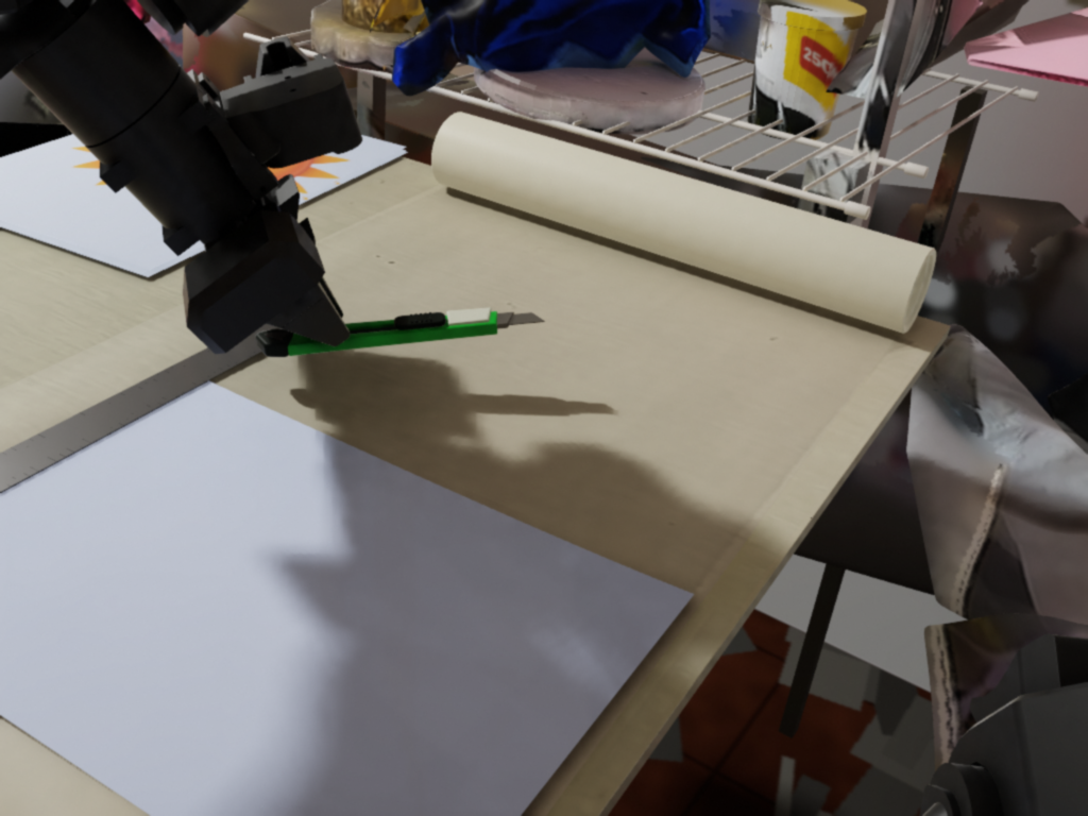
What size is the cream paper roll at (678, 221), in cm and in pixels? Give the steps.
True size ≈ 37.4 cm
Endpoints: (432, 150), (926, 293)
Size in the image = √((926 - 432)² + (293 - 150)²) = 514 px
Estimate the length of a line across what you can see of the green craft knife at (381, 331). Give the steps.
True size ≈ 13.4 cm
Endpoints: (290, 341), (537, 315)
Size in the image = √((537 - 290)² + (341 - 315)²) = 248 px
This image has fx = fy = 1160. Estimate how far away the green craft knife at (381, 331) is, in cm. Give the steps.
Distance = focal length × true size / size in the image = 1160 × 13.4 / 248 = 62.7 cm
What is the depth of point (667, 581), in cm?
51.9
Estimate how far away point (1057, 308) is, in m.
1.160
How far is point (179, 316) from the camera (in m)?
0.686
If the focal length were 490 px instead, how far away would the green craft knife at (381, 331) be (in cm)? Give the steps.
Distance = focal length × true size / size in the image = 490 × 13.4 / 248 = 26.5 cm
